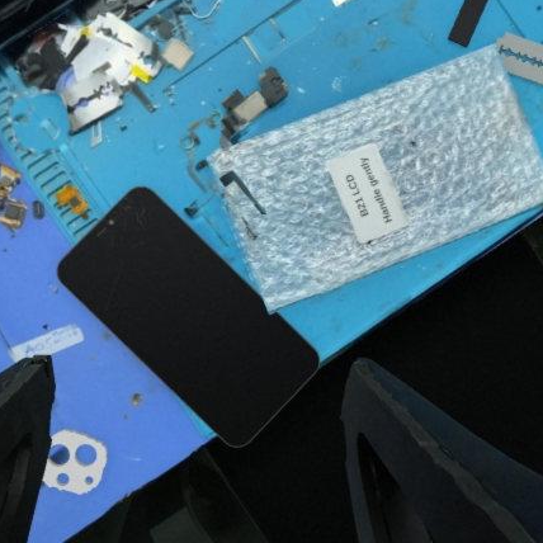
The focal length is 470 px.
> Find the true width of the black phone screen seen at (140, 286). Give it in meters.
0.072 meters
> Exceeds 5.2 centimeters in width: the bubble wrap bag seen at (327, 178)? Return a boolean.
True
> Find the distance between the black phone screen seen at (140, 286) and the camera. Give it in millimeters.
258 millimeters
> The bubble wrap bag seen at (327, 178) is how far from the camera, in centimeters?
25.9 centimeters
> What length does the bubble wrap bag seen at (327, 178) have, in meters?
0.174 meters
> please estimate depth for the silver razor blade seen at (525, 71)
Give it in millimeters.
265 millimeters
